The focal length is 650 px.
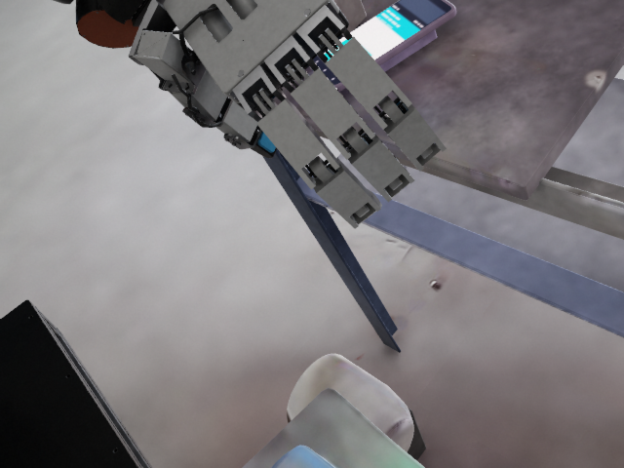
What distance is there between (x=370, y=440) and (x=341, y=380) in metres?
0.63

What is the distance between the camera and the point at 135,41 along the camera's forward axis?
1.657 feet

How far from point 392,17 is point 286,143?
1.227 feet

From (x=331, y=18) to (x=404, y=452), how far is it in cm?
32.8

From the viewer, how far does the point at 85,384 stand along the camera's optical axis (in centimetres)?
123.5

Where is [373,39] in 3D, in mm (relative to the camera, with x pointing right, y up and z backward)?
(71, 223, -749)

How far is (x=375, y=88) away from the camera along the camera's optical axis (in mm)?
447

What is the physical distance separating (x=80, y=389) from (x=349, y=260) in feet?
1.85

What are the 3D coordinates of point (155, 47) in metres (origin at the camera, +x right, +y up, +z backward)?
(-0.118, 0.141, -0.493)

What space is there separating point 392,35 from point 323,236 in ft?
1.61

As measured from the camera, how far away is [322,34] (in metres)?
0.45

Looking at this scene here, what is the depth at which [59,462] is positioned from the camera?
1116 mm

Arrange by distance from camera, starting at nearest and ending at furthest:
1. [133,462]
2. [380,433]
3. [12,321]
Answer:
1. [380,433]
2. [133,462]
3. [12,321]

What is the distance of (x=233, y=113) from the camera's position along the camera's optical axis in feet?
1.87

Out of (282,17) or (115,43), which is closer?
(282,17)

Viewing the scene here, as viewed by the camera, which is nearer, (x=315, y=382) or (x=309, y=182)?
(x=309, y=182)

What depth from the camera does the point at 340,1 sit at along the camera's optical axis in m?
0.79

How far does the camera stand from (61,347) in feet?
4.41

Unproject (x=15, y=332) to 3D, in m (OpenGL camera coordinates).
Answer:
(-0.625, -0.208, -1.374)

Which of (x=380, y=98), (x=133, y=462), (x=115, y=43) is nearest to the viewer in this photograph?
(x=380, y=98)

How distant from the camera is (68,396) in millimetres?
1211

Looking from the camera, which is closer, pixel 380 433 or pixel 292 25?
pixel 292 25

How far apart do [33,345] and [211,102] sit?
0.98 metres
